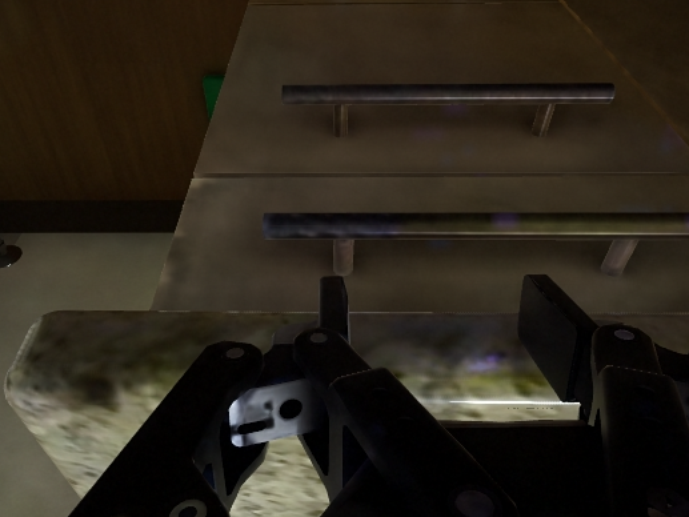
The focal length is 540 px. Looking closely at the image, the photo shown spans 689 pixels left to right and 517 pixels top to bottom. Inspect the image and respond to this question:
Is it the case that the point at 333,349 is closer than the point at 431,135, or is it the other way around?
the point at 333,349

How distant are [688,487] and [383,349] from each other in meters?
0.116

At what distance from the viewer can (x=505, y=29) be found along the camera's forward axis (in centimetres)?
46.8

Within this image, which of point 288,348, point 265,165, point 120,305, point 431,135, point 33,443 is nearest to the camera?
point 288,348

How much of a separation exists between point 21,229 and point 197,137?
16.56 inches

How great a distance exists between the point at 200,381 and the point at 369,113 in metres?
0.287

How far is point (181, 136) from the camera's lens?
3.428 ft

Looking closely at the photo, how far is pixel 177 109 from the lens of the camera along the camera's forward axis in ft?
3.298

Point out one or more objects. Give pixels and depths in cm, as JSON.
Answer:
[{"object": "drawer", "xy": [312, 123], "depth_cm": 35.2}]

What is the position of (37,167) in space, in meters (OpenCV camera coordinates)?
(-0.637, -0.190, 1.086)

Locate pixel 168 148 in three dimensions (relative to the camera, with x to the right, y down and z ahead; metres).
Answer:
(-0.354, -0.221, 1.063)

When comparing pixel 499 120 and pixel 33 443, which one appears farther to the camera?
pixel 33 443

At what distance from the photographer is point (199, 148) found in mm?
1065

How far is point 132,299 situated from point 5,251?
11.00 inches

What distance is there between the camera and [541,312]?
5.97 inches

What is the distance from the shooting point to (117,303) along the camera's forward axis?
0.949 metres

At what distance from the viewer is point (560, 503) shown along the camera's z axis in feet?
0.265

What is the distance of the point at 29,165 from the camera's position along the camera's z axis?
1.083m
